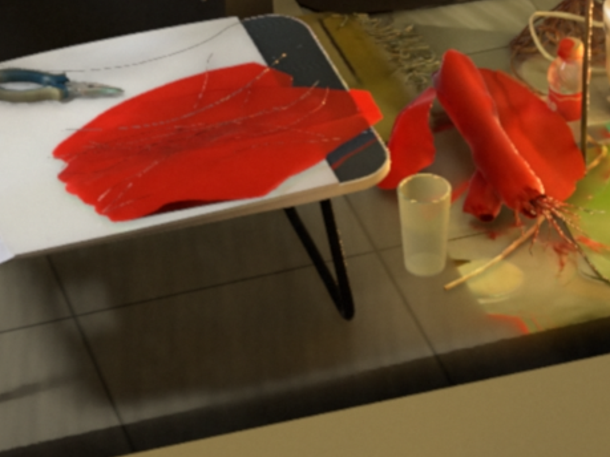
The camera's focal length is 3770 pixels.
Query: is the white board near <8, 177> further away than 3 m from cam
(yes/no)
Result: Yes
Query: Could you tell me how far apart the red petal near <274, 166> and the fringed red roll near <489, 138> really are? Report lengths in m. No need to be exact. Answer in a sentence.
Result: A string stretched from the red petal near <274, 166> to the fringed red roll near <489, 138> would measure 0.5 m.
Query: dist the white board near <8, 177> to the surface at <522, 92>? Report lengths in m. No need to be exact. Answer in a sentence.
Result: Measured in 3D, the distance from the white board near <8, 177> to the surface at <522, 92> is 0.8 m.
